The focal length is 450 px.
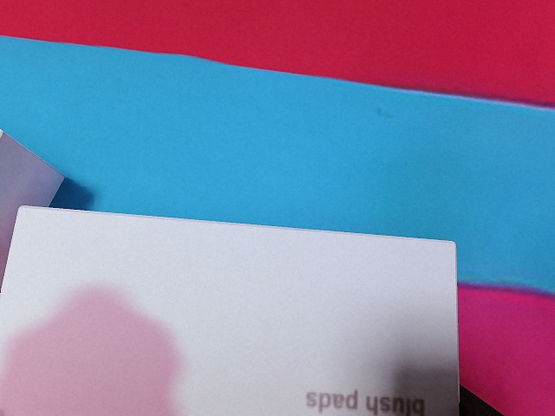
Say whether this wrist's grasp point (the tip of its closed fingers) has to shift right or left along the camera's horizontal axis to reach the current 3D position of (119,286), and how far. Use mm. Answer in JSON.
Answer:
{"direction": "left", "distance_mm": 20}

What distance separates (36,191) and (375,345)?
4.06 inches

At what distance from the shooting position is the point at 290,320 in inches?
3.35

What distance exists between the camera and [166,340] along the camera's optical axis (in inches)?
3.26

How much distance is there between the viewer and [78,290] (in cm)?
8.4

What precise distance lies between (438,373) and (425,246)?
2.4cm

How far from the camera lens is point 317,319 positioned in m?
0.09

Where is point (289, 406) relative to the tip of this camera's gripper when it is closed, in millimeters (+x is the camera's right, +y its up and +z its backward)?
(12, 3, 22)

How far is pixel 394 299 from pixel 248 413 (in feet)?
0.11

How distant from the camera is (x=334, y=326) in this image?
0.280 feet

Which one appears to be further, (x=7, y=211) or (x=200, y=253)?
(x=7, y=211)

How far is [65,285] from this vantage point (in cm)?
8.4

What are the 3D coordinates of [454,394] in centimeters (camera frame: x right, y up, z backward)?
(3.3, -3.5, -8.4)

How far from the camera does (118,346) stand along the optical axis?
8.2 cm

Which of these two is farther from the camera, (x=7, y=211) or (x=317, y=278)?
(x=7, y=211)

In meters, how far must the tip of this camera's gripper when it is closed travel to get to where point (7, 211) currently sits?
0.07

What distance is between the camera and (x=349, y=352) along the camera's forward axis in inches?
3.32

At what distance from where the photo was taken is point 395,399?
0.08m

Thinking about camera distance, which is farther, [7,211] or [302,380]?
[7,211]

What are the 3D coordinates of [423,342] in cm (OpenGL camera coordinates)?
(2.8, -2.5, -8.6)

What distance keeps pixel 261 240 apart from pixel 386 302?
2.7 centimetres

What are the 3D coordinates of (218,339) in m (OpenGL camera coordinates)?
(-0.011, -0.024, -0.083)

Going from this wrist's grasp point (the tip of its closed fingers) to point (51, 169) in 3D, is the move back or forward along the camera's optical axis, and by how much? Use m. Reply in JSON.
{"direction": "forward", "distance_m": 0.029}
